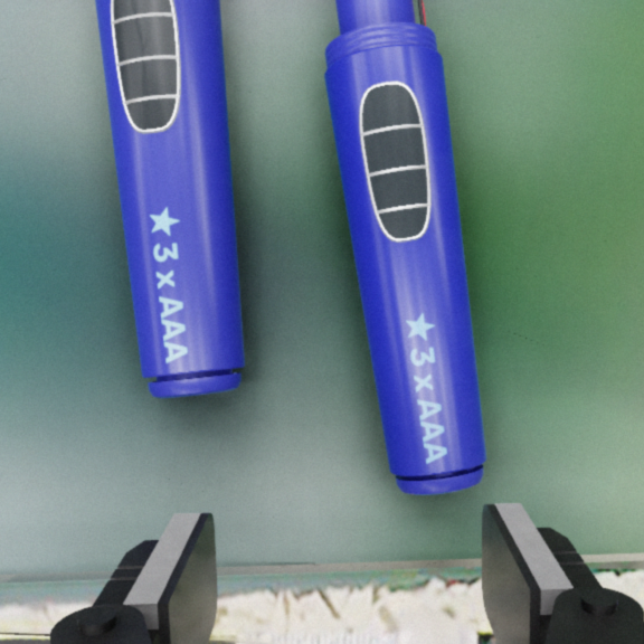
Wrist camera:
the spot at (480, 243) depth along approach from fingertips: 144 millimetres
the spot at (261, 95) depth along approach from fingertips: 149 millimetres
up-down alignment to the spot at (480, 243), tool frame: 53 millimetres up
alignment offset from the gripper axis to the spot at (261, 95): 29 millimetres left and 106 millimetres up
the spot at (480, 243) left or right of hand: Right
